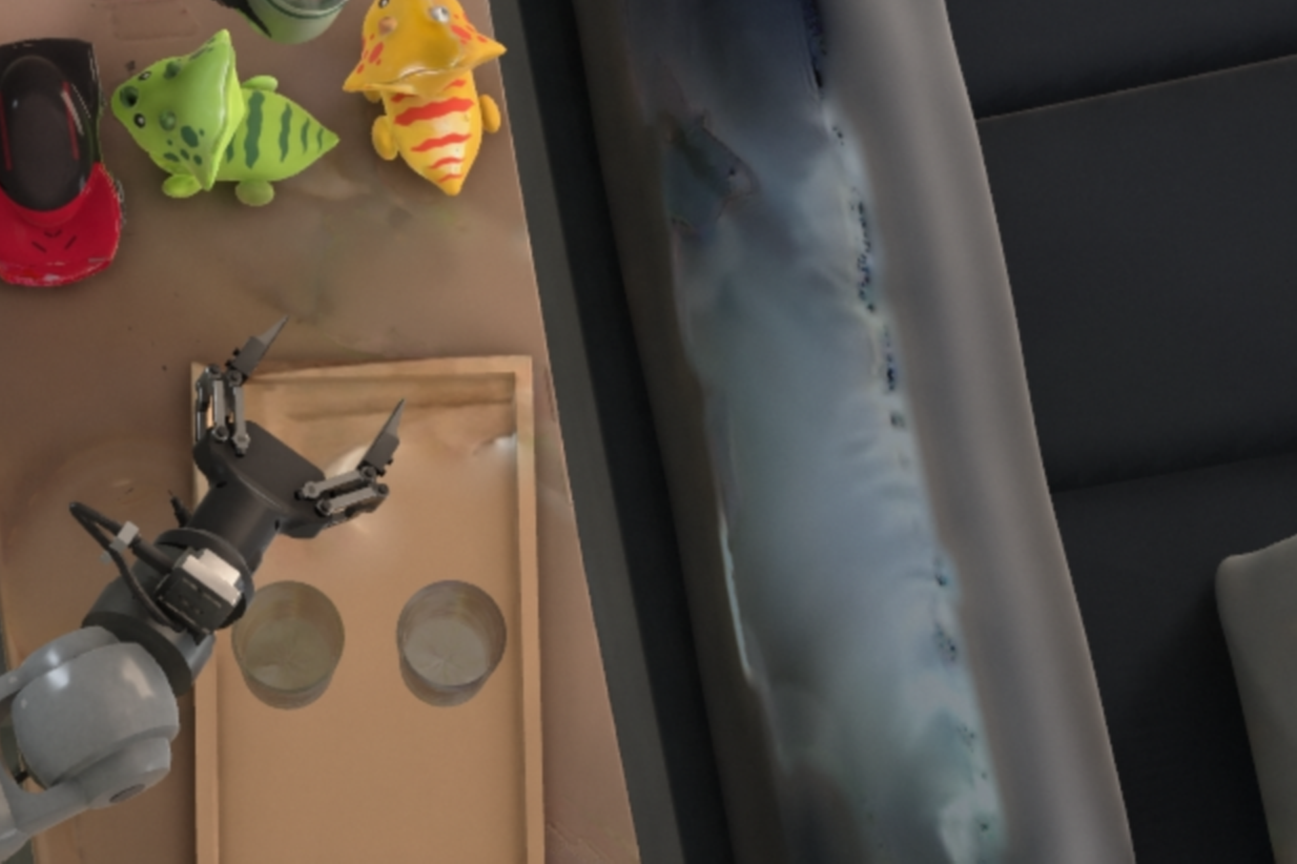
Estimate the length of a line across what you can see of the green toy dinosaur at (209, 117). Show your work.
Physical size ≈ 11.8 cm
Endpoints: (161, 61), (272, 190)
Size in the image = √((272 - 161)² + (190 - 61)²) = 170 px
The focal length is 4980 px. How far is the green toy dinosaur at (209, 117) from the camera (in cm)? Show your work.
Depth = focal length × physical size / size in the image = 4980 × 11.8 / 170 = 345.7 cm
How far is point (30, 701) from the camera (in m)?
2.87
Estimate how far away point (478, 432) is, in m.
3.32
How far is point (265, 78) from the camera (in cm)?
334.0
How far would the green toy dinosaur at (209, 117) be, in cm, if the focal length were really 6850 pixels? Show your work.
Depth = focal length × physical size / size in the image = 6850 × 11.8 / 170 = 475.5 cm
